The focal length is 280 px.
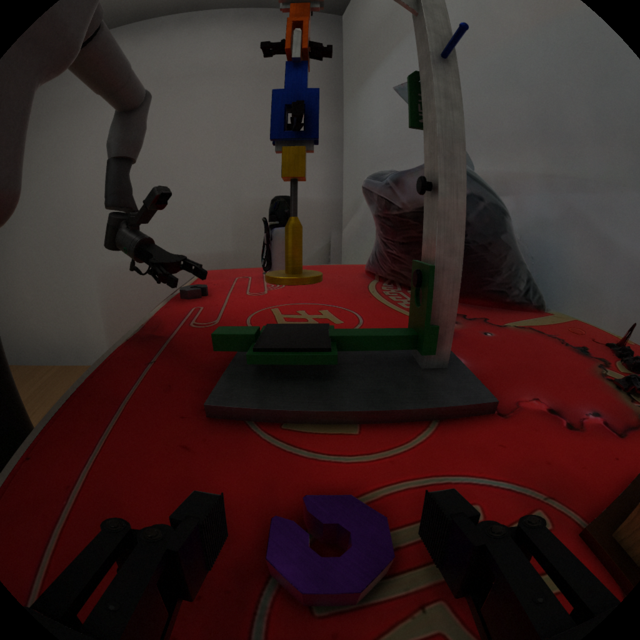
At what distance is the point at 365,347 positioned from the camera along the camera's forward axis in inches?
7.99

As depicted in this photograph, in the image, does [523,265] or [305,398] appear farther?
[523,265]

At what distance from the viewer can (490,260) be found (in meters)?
0.385

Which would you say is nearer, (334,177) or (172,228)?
(172,228)

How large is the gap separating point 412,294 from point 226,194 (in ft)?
5.805

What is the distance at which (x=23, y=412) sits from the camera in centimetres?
14.7

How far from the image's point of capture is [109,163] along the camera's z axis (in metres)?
0.438

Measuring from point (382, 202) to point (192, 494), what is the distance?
46.2cm

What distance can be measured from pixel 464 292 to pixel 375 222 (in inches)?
8.37

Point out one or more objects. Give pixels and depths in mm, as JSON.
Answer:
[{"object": "green platform", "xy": [315, 350], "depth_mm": 184}, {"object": "hanger", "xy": [295, 271], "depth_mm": 189}, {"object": "small weight", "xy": [316, 579], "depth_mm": 58}, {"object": "blue block", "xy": [294, 74], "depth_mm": 143}]

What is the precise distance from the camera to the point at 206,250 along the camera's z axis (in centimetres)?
172.6

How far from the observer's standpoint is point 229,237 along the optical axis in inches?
68.32

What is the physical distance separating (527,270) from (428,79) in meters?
0.383

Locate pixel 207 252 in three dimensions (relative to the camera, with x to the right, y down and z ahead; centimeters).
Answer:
(-74.0, -44.1, 173.2)

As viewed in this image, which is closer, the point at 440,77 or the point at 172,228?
the point at 440,77

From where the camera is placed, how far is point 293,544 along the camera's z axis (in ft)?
0.231

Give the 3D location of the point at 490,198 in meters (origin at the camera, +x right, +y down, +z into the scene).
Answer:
(0.255, -0.181, 0.345)

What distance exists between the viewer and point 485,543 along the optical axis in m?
0.039
